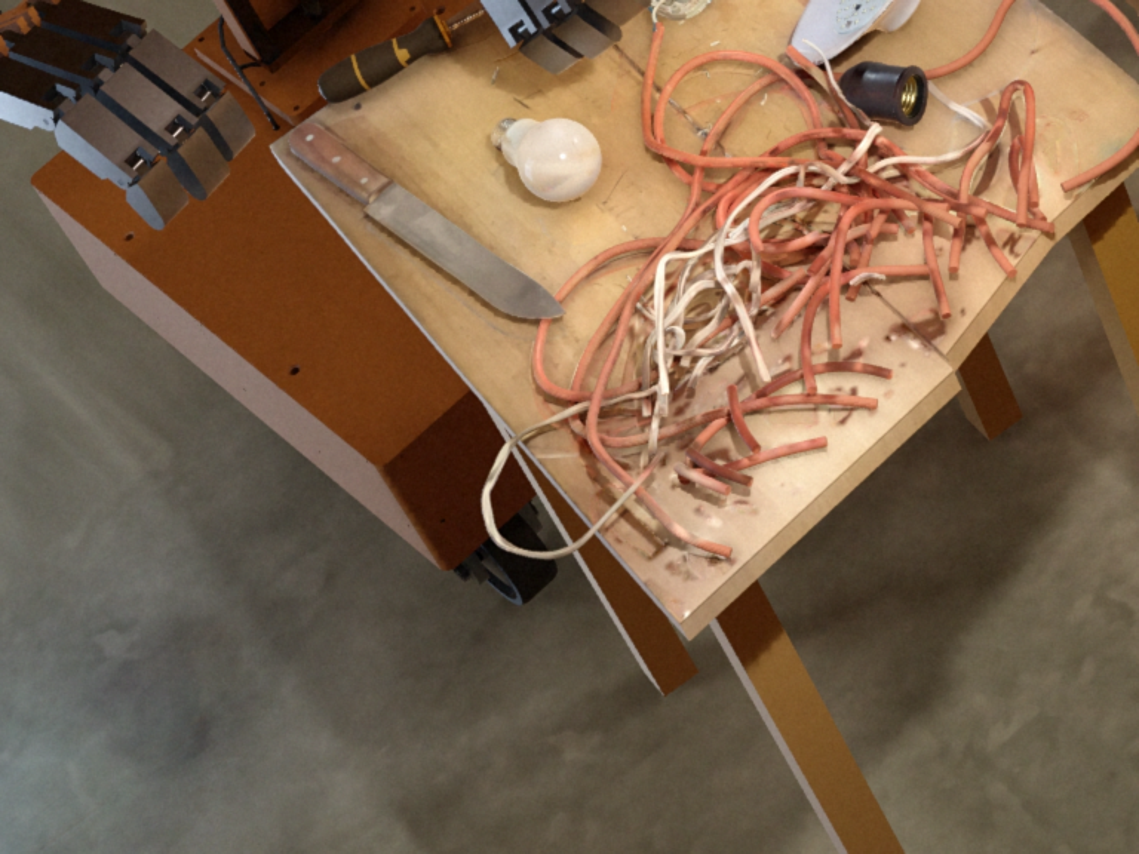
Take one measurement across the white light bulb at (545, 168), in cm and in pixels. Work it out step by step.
Physical size ≈ 5.6 cm
Opposite edges: (545, 200), (547, 120)
Apparent size = √((547 - 545)² + (200 - 120)²) = 80 px
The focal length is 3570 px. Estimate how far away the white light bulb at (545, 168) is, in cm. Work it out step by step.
Distance from the camera = focal length · physical size / apparent size = 3570 · 5.6 / 80 = 249.9 cm
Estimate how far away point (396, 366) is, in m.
3.112
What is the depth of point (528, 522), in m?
3.258
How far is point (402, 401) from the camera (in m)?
3.083
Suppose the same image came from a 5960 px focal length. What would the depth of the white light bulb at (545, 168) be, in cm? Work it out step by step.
Distance from the camera = focal length · physical size / apparent size = 5960 · 5.6 / 80 = 417.2 cm
